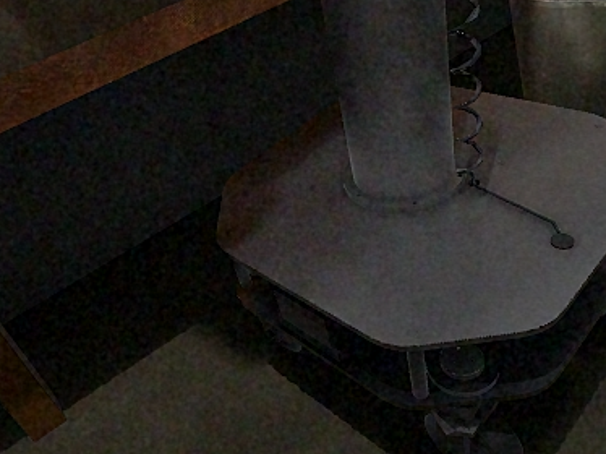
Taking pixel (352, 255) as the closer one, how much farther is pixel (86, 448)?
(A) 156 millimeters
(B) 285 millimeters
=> B
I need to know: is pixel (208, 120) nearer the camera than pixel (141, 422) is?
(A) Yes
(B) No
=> B
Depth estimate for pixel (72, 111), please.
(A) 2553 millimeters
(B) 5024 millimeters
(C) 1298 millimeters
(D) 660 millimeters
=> C
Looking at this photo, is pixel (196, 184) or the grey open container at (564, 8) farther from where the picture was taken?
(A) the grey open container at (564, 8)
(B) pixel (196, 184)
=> B
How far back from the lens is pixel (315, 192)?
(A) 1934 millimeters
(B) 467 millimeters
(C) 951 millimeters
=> C
